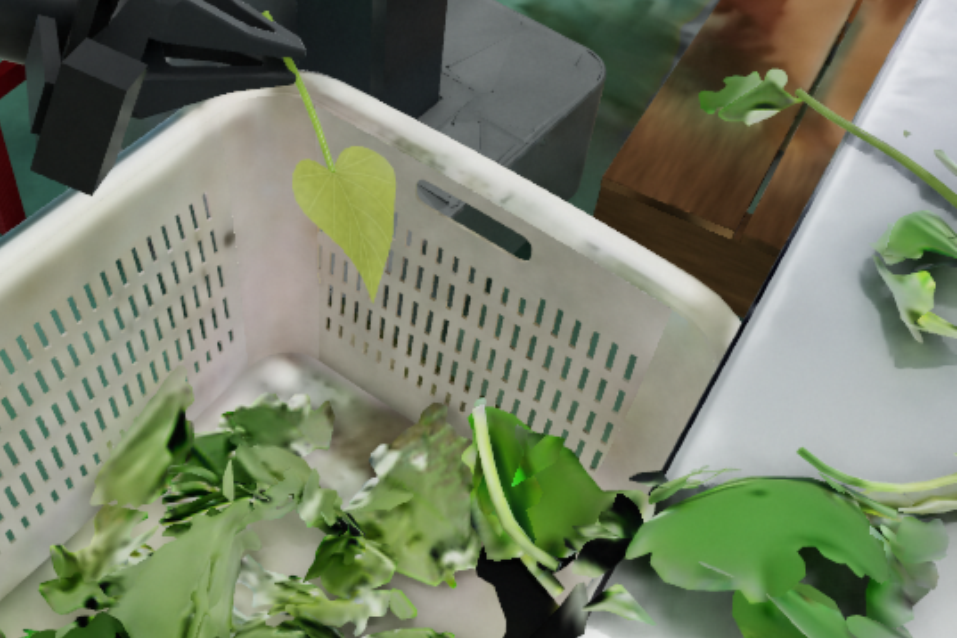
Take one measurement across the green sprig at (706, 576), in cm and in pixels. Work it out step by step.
True size ~ 12.5 cm
Opposite edges: (483, 542), (912, 609)
Size in pixels = sqrt((912 - 483)**2 + (609 - 542)**2) = 434 px
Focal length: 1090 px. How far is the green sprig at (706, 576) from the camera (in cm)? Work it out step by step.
Distance = focal length * true size / size in pixels = 1090 * 12.5 / 434 = 31.4 cm
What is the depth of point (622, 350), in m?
0.737
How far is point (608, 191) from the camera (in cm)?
136.6
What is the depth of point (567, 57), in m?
1.318
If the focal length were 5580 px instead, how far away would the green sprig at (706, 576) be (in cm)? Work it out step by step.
Distance = focal length * true size / size in pixels = 5580 * 12.5 / 434 = 160.7 cm
